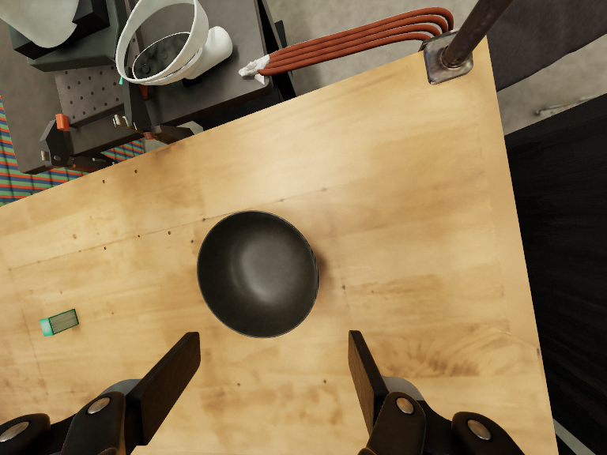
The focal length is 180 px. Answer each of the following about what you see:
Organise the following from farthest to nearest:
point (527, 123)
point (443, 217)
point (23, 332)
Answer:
point (527, 123) → point (23, 332) → point (443, 217)

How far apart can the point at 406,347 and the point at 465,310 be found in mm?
96

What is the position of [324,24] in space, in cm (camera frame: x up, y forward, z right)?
(105.5, 95.6, 10.9)

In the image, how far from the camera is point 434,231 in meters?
0.26

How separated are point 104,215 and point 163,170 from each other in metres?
0.17

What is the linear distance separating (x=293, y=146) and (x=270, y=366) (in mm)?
370

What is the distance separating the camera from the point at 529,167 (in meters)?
0.32

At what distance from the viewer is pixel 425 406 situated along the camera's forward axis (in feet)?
0.21

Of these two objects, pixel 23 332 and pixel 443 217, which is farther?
pixel 23 332

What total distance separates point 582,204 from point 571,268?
4.00 inches

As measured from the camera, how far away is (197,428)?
0.36 m

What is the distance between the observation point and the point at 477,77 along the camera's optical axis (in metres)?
0.23

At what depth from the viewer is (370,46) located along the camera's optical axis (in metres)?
0.27

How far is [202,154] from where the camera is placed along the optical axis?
1.031 ft

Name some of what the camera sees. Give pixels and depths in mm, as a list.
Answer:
- bowl (239, 289): 299 mm
- green block (68, 320): 385 mm

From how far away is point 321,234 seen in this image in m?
0.29

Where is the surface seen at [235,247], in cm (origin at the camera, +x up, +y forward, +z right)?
(-3.3, 29.8, -11.0)

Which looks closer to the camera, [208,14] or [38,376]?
[208,14]
